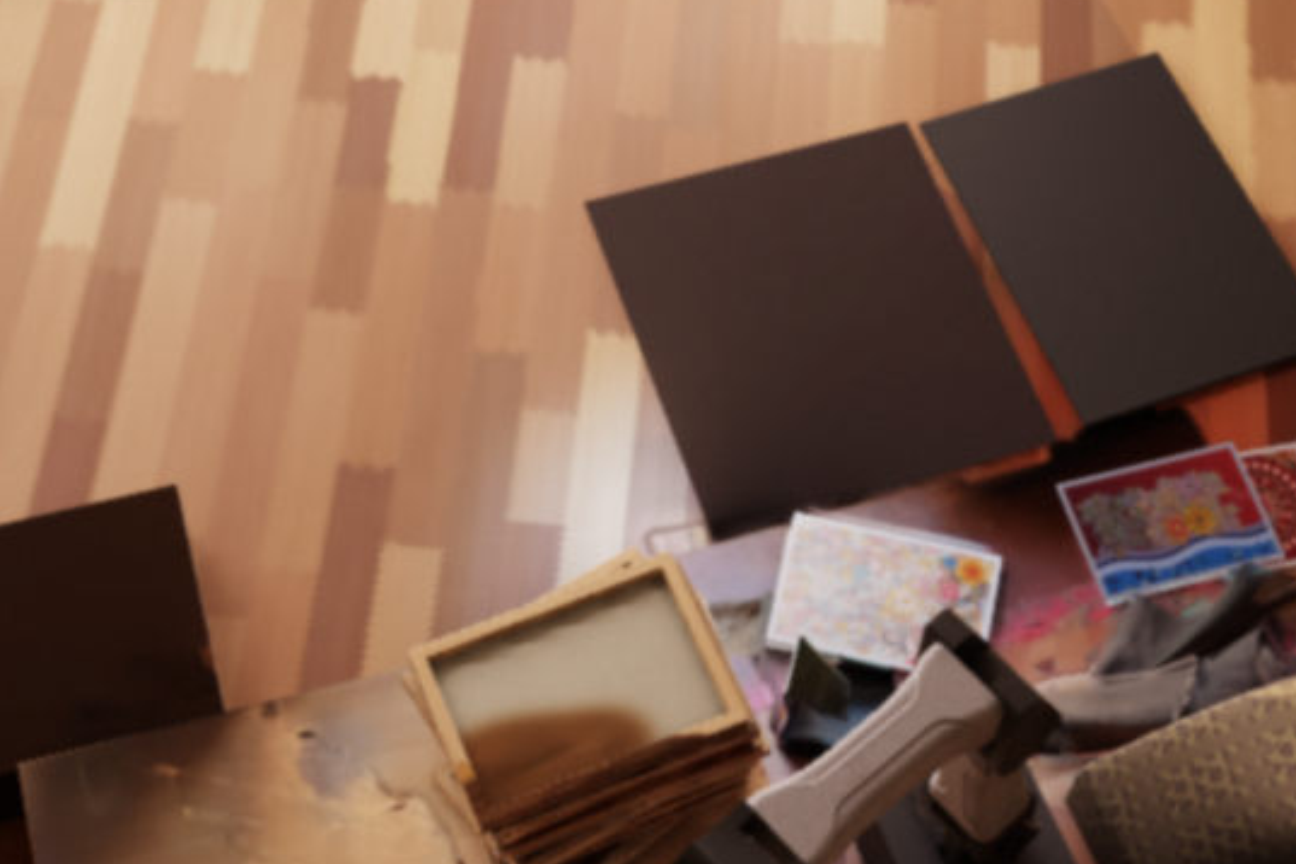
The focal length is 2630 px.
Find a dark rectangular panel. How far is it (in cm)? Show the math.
Pixel: (882, 324)
Opposite edges: (654, 385), (974, 263)
Size in pixels = sqrt((974 - 654)**2 + (385 - 263)**2) = 342 px
Physical size ~ 35.4 cm
Distance from the camera = focal length * physical size / size in pixels = 2630 * 35.4 / 342 = 272.2 cm
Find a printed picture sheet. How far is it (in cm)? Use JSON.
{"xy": [1171, 520], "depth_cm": 248.5}
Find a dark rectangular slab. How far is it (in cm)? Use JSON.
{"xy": [1166, 283], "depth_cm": 263.1}
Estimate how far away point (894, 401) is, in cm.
255.1
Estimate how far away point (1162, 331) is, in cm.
259.9
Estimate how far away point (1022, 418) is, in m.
2.545
